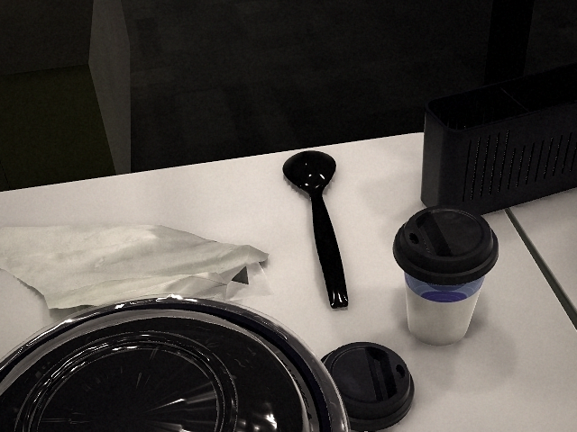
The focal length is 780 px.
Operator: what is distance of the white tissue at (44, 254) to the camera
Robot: 761 millimeters
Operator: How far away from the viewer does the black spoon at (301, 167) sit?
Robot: 832 millimeters
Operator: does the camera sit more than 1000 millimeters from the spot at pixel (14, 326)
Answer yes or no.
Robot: No
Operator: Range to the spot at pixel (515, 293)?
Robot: 694 millimeters
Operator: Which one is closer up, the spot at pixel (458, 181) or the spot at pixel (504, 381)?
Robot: The spot at pixel (504, 381)
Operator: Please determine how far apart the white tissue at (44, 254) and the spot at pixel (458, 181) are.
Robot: 404 millimeters
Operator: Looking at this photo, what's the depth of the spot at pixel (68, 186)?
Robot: 859 millimeters
